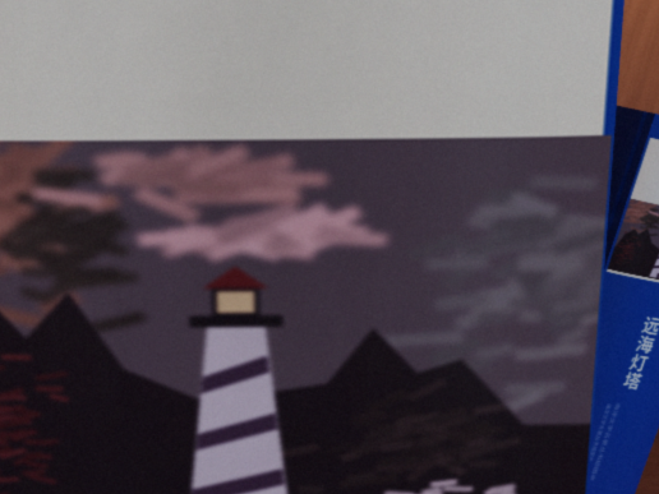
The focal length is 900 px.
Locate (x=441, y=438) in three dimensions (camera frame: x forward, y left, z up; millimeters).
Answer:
(64, -8, -14)

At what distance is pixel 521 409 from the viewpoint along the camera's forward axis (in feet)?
0.21

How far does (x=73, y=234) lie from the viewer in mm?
60

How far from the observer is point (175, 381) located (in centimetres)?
6.2

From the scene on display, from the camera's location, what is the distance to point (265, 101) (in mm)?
59

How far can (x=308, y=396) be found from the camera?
63 mm

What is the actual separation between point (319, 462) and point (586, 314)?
0.86 inches

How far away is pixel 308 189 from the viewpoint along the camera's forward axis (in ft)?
0.20

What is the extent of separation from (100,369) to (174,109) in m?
0.02

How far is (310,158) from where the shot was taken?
59 mm

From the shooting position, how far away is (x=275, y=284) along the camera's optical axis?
61 millimetres

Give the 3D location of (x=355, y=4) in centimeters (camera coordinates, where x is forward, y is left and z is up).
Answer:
(5.8, -0.2, 1.5)

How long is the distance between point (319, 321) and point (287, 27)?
20 mm

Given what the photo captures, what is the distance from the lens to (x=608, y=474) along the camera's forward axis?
1.316 ft

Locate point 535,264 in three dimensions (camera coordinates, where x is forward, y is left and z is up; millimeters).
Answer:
(63, -14, -1)

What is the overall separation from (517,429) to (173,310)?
2.6 centimetres
